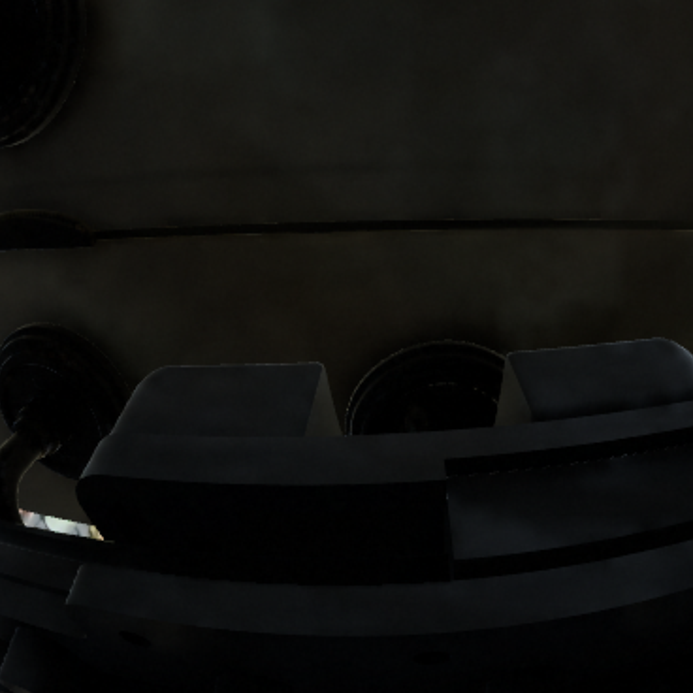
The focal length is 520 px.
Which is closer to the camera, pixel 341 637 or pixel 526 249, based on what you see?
pixel 341 637

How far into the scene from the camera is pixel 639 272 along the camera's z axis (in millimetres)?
145

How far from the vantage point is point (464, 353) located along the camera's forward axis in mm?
153

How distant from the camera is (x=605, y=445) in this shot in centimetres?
3.6

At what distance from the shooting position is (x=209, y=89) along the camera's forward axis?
13.3 centimetres

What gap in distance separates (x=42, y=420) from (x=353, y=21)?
6.45 inches

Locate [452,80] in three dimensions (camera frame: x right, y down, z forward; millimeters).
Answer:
(28, -73, 126)

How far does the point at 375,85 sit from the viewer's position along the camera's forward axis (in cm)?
12.9

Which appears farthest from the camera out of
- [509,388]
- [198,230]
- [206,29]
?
[198,230]

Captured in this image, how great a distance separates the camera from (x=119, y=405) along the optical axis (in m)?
0.174

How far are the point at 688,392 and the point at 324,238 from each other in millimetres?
122

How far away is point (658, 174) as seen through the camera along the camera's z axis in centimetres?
13.1

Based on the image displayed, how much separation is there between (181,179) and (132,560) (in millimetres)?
128

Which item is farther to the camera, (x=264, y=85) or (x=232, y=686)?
(x=264, y=85)

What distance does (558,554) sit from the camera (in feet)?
0.100

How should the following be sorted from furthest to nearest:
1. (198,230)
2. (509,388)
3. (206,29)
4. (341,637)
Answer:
(198,230) > (206,29) > (509,388) > (341,637)

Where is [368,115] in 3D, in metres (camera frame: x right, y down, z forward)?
(0.005, -0.063, 0.133)

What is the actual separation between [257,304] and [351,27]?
0.286 ft

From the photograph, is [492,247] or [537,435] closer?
[537,435]

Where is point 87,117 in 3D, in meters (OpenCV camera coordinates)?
(-0.084, -0.068, 0.139)

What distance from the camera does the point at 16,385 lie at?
6.75 inches

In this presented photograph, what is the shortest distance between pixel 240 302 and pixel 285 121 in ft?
0.188
